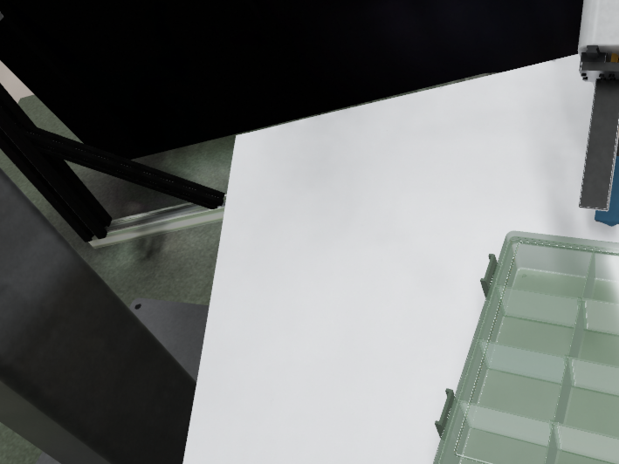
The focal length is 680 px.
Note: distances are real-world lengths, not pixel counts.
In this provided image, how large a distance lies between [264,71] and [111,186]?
0.61 meters

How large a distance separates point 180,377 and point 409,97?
1.445 ft

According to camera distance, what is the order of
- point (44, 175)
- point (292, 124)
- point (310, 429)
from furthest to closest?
point (44, 175) > point (292, 124) > point (310, 429)

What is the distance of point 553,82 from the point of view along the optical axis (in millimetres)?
691

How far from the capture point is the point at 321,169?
72.2 cm

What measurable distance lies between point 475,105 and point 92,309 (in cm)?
45.5

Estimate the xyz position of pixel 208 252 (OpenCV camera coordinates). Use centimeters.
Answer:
(-25.3, 5.1, 174.9)

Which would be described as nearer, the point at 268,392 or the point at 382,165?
the point at 268,392

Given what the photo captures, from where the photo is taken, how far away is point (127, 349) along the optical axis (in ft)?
2.54

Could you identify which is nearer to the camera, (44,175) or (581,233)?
(581,233)

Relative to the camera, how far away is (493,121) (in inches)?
26.87

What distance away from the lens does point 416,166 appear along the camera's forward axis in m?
0.68

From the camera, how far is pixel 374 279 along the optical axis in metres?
0.60

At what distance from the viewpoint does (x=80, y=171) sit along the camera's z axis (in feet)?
7.22

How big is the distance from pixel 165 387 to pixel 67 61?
3.998 ft

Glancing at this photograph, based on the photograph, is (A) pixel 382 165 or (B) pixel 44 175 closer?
(A) pixel 382 165

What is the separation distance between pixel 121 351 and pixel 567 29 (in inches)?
53.29

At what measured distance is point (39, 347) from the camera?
0.67m

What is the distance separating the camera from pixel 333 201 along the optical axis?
26.95 inches

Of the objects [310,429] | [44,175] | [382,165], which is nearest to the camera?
[310,429]

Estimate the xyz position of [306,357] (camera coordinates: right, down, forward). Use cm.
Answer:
(-0.1, 10.5, 57.1)

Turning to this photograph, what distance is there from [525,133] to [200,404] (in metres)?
0.40

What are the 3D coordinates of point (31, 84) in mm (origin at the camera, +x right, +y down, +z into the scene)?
(-737, -397, 1877)
